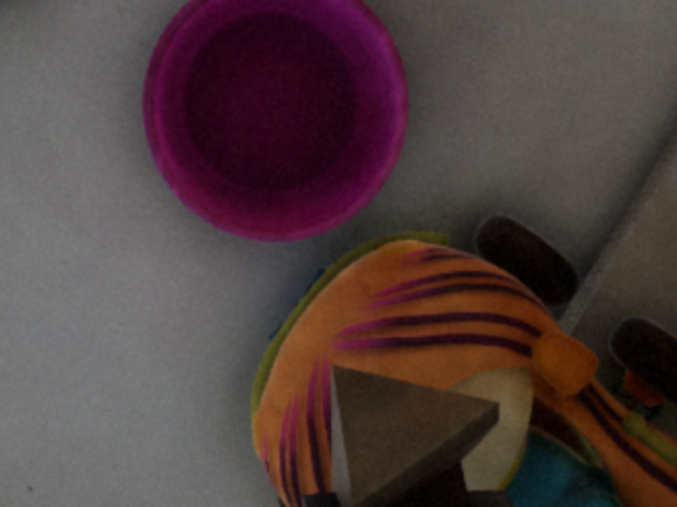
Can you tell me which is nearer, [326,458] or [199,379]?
[326,458]

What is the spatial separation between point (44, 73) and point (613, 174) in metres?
0.152

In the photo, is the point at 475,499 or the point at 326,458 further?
the point at 326,458

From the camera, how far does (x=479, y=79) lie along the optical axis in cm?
28.0

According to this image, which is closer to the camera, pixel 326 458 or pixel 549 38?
pixel 326 458

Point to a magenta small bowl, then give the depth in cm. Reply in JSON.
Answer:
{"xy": [228, 121], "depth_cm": 27.1}

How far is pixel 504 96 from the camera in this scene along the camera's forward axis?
0.281 metres

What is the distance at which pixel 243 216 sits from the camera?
254 millimetres

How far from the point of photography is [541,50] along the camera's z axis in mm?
280

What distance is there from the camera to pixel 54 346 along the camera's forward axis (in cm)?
28.0

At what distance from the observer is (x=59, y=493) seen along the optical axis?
288 mm

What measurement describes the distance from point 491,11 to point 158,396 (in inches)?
5.29

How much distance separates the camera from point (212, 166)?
0.269 meters

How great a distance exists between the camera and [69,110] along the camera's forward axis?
269mm

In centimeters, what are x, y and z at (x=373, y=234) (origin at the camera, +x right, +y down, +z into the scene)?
(0.9, -0.5, 28.4)

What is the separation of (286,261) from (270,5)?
0.220 ft

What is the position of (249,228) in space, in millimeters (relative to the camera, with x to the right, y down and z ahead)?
(-21, -6, 244)

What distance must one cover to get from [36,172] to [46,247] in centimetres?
2.0
